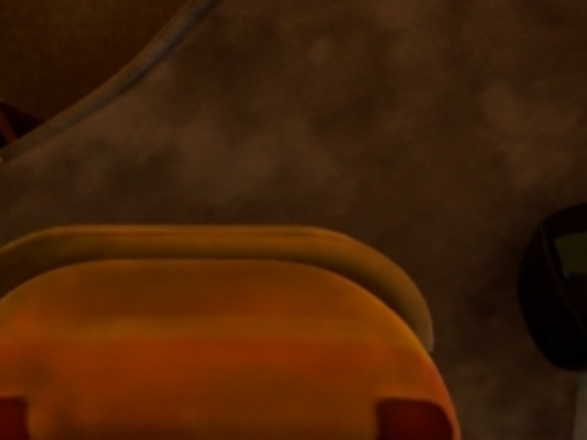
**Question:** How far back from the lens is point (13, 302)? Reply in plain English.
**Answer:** The camera is separated from point (13, 302) by 5.3 in.

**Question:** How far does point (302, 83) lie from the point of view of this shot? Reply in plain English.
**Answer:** Along the camera's viewing axis, point (302, 83) is 11.4 in out.

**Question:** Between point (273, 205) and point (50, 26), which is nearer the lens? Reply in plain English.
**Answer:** Of point (50, 26) and point (273, 205), the camera is closer to point (273, 205).

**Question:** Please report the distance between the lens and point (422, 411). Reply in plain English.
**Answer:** Point (422, 411) appears at a camera distance of 5.0 in.

